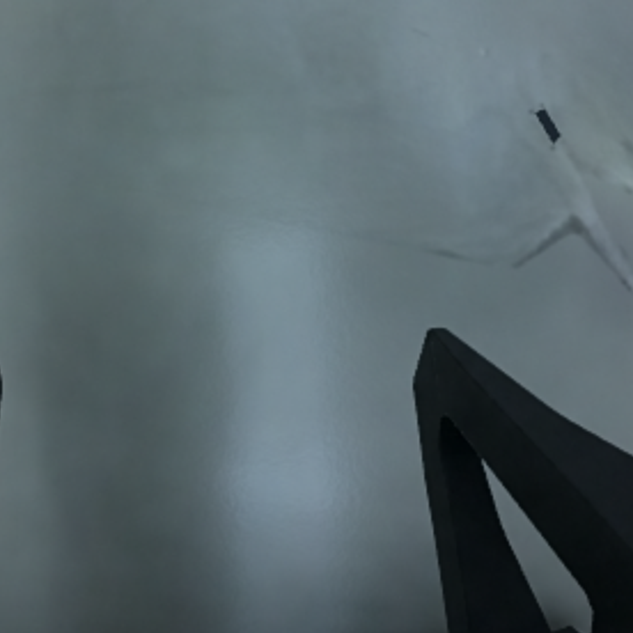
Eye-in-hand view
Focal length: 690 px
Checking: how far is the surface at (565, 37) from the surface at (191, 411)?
335 mm

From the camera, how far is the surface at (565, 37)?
417 mm

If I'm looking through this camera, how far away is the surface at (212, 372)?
387 mm

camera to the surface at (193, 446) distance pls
387 mm

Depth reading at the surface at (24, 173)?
364 mm

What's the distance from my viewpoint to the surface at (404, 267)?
403 mm

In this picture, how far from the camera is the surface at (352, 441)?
402 mm

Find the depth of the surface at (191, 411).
386 mm

